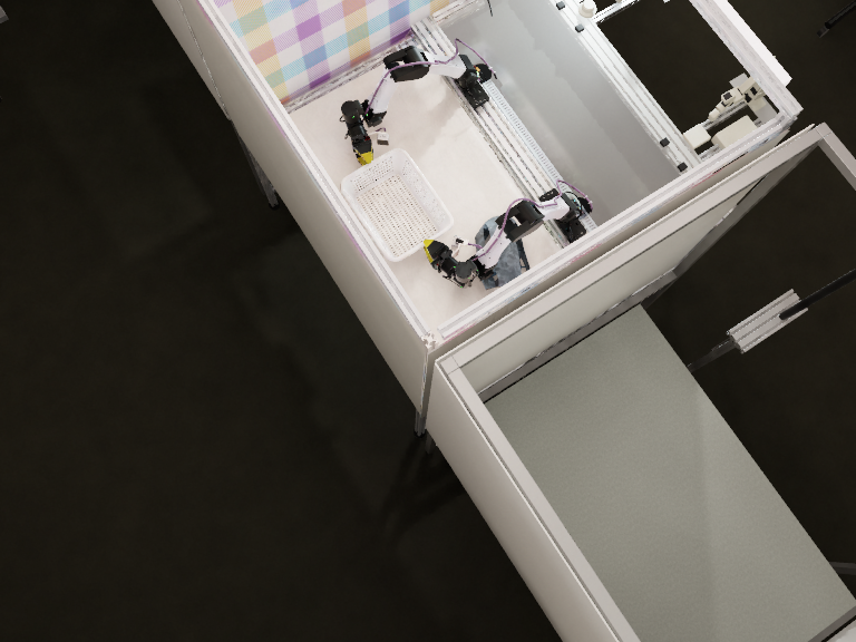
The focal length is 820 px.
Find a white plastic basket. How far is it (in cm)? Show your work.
Position in the image: (387, 251)
Opposite edges: (364, 226), (428, 182)
Size in the image = √((428 - 364)² + (226 - 182)²) = 78 px
Real size ≈ 26.9 cm
Depth = focal length · real size / size in the image = 820 · 26.9 / 78 = 282.8 cm
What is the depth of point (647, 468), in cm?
266.9
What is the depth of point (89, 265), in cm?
359.3
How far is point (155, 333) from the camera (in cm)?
352.3
